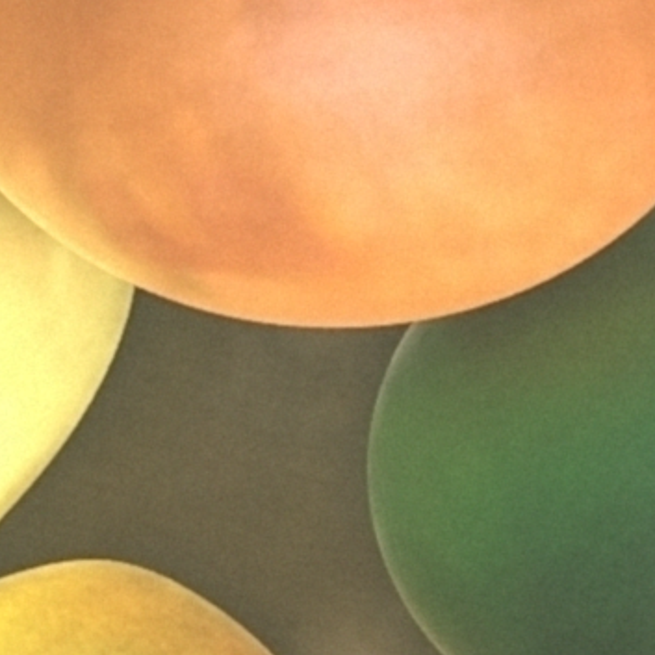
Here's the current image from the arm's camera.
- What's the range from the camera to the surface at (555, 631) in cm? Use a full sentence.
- The z-distance from the camera to the surface at (555, 631) is 15.1 cm.
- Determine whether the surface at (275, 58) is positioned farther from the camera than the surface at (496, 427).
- no
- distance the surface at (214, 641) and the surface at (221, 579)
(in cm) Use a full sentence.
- From the surface at (214, 641) to the surface at (221, 579) it is 4.3 cm.
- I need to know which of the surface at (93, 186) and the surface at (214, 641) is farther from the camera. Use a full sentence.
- Between the surface at (93, 186) and the surface at (214, 641), the one lying at greater depth is the surface at (214, 641).
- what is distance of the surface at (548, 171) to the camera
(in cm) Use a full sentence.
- The surface at (548, 171) lies at roughly 12.4 cm from the camera.
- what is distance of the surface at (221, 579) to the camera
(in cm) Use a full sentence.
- The surface at (221, 579) sits 21.2 cm from the camera.
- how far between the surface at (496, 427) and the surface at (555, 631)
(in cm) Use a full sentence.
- The estimated distance from the surface at (555, 631) to the surface at (496, 427) is 1.9 cm.
